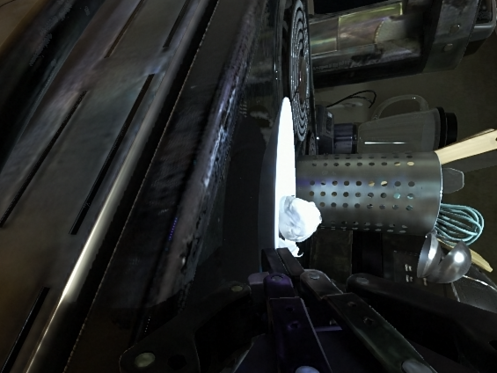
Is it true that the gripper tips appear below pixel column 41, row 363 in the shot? no
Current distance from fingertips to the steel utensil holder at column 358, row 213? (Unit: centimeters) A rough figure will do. 27
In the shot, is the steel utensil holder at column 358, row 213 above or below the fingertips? above
